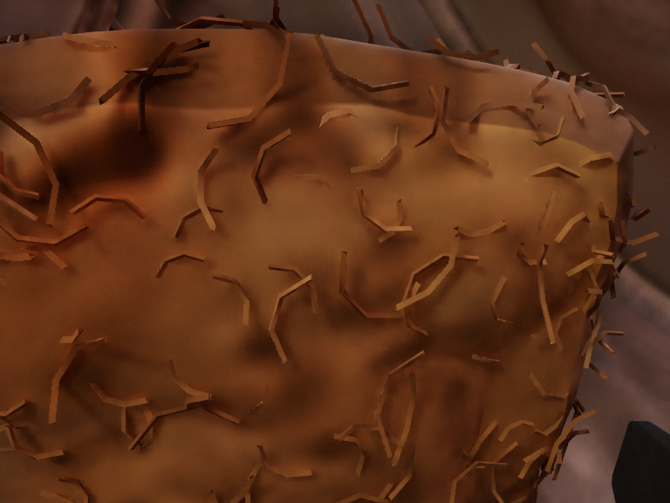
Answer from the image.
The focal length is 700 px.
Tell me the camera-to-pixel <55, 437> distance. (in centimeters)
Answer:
approx. 7.8 cm
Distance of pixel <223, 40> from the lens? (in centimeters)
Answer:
approx. 7.2 cm
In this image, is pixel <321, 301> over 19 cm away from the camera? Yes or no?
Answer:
no
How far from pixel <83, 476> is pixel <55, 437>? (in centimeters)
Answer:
approx. 0.6 cm
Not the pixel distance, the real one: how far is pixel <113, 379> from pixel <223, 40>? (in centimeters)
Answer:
approx. 3.8 cm
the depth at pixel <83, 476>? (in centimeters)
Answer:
approx. 8.0 cm
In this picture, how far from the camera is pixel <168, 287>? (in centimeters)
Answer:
approx. 7.3 cm
